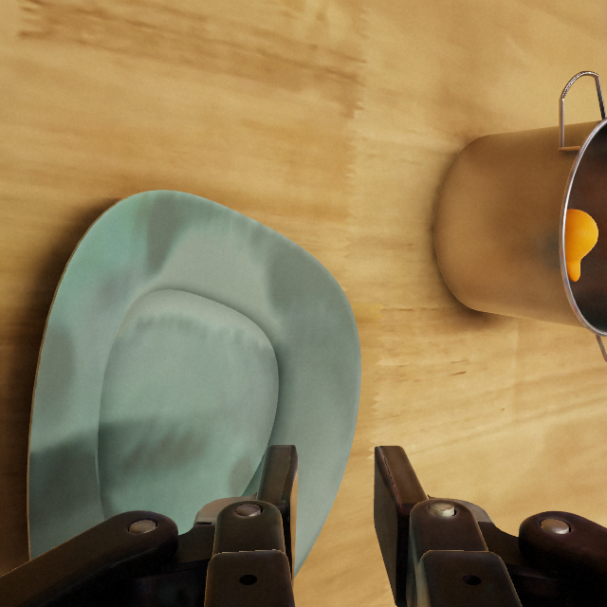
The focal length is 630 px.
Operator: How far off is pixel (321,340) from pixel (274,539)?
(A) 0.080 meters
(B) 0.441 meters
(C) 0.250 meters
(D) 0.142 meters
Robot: (D)
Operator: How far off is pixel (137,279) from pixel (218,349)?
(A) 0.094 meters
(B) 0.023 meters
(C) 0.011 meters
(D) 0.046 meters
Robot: (D)
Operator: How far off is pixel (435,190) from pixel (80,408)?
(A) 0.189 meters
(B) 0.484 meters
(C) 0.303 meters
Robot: (A)
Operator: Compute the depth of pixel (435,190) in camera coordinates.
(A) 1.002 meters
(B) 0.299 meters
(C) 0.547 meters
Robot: (B)
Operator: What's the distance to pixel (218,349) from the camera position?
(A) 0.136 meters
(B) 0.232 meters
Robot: (B)
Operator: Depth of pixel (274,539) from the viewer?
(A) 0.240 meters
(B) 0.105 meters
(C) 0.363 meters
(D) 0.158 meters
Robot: (B)
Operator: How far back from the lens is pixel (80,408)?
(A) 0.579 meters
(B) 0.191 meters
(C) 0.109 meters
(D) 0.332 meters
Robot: (B)
